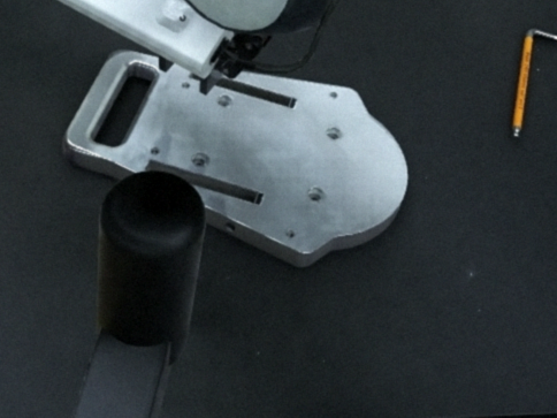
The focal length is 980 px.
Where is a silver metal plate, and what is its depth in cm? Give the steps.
Pixel: (254, 174)
Edge pixels: (98, 74), (398, 211)
Span in pixels = sqrt((398 - 98)^2 + (211 - 74)^2) = 330 px
Physical span: about 28.4 cm
Depth = focal length * physical span / span in pixels = 980 * 28.4 / 330 = 84.3 cm
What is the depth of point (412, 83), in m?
0.936
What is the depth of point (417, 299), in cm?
77.0
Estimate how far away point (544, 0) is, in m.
1.056
